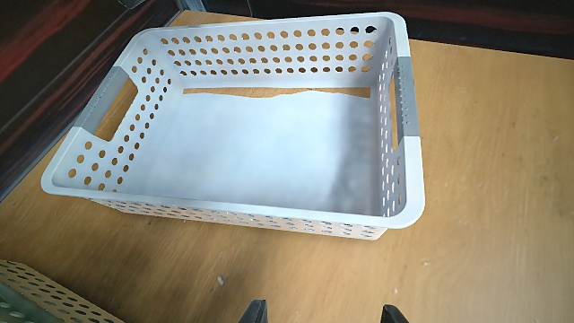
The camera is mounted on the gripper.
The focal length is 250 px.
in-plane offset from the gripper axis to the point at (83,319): left 16.5 cm; down 9.0 cm
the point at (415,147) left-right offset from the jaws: right 6.6 cm
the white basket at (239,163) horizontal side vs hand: left
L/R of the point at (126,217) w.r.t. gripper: left
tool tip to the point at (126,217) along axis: 15.5 cm
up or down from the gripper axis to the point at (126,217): down
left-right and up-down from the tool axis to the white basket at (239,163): left 8.0 cm; down 2.4 cm
